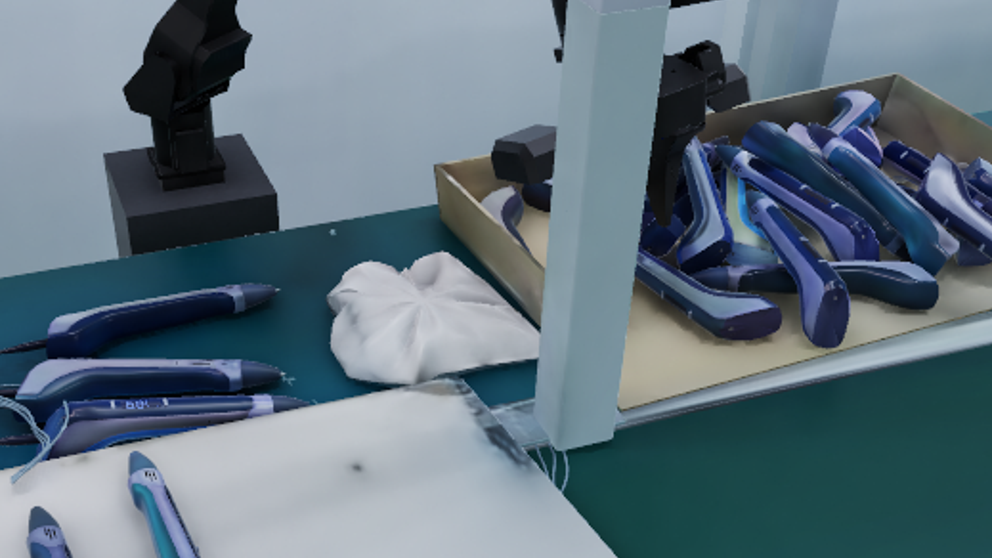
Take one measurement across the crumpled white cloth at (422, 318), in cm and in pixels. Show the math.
Real size ≈ 13.6 cm
Edges: (333, 332), (512, 305)
Apparent size = √((512 - 333)² + (332 - 305)²) = 181 px
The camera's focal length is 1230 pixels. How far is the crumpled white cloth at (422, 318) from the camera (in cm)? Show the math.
Distance from the camera = focal length · real size / apparent size = 1230 · 13.6 / 181 = 92.4 cm
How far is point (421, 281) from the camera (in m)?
0.94
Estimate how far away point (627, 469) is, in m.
0.81
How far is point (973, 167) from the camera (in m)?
1.06
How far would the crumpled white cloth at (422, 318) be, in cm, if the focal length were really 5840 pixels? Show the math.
Distance from the camera = focal length · real size / apparent size = 5840 · 13.6 / 181 = 438.8 cm
